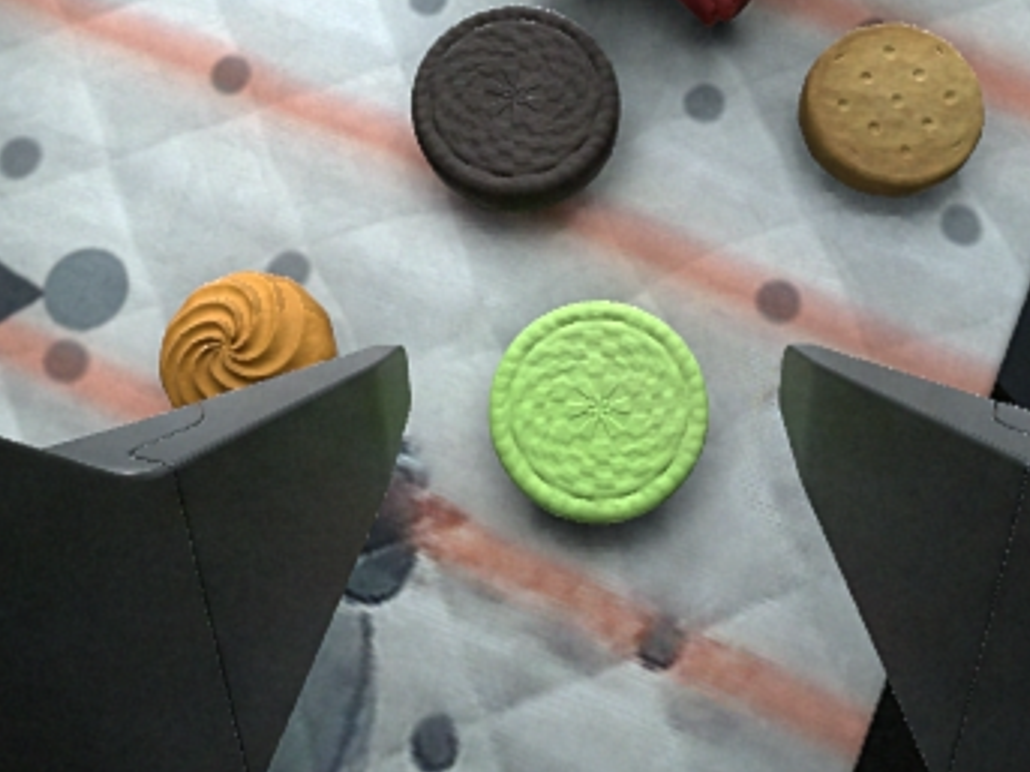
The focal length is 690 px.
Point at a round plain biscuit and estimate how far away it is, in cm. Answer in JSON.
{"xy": [875, 124], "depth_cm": 14.0}
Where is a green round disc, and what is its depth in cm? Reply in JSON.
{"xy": [617, 452], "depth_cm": 12.5}
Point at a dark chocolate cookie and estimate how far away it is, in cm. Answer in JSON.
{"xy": [539, 130], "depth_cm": 13.6}
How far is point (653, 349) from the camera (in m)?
0.128
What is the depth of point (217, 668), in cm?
6.0
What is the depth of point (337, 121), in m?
0.147
